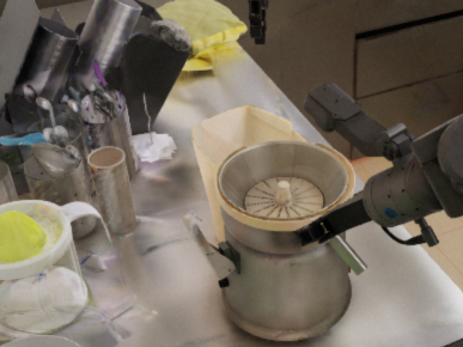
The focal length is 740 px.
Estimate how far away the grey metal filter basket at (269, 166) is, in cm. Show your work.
Actual span ≈ 18.2 cm
Edges: (219, 180), (348, 180)
Span in the image = 348 − 219 = 129 px
Distance = focal length × actual span / span in the image = 740 × 18.2 / 129 = 104.4 cm
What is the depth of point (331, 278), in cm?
108.5
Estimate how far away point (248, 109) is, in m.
1.27
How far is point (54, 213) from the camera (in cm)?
113.9
